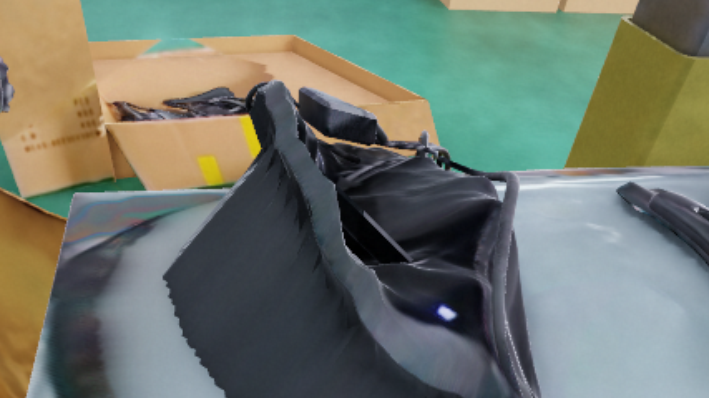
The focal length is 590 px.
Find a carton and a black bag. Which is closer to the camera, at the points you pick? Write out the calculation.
Carton: at (65, 136), depth: about 162.4 cm
Black bag: at (289, 269), depth: about 29.1 cm
Depths: 29.1 < 162.4
Closer to the camera: black bag
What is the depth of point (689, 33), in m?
0.649
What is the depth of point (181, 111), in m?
1.901
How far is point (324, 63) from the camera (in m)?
2.262
